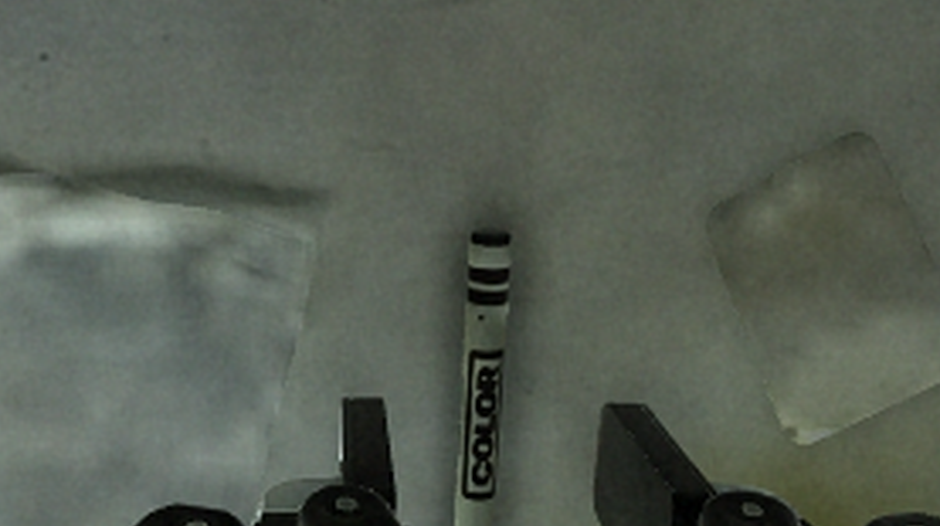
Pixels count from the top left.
Align with the point at 218,113: left or right?
Left
How far in front of the end effector tip, along its axis, is the black crayon? (Unit: millimetres)
Approx. 15 mm
How should the TCP move vertically in its camera image, up or down, to point straight at the point at 218,113?
Up
Estimate the vertical offset, in the end effector's frame, from the end-effector axis to the black crayon. (Unit: millimetres)
Up: 9 mm
Along the gripper's forward direction, how far do the fingertips have left to the point at 218,113? (Unit: millimetres)
Approx. 23 mm
